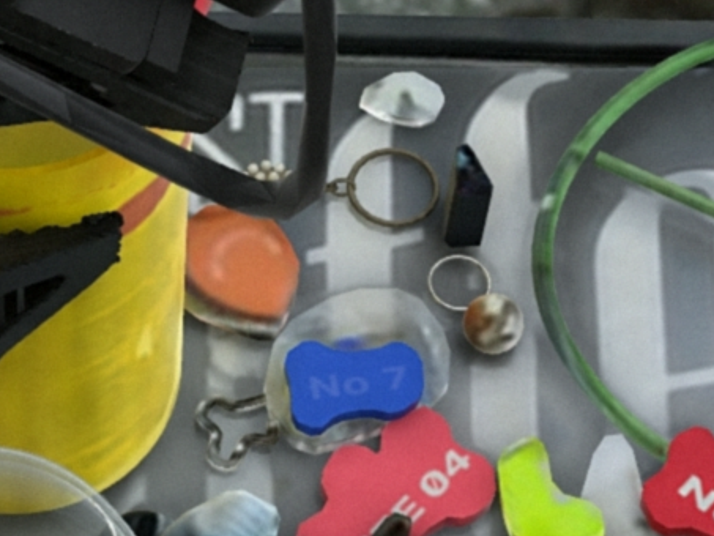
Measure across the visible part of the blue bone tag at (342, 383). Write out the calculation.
Physical span ≈ 3.3 cm
Edges: (288, 391), (422, 372)
Span in the image = √((422 − 288)² + (391 − 372)²) = 135 px
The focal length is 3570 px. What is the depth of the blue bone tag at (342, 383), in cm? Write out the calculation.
Distance = focal length × physical span / span in the image = 3570 × 3.3 / 135 = 87.3 cm
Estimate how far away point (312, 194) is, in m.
0.541
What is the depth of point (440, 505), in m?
0.855
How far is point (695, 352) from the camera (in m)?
0.883
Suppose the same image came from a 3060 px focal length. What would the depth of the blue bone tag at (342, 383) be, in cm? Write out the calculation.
Distance = focal length × physical span / span in the image = 3060 × 3.3 / 135 = 74.8 cm
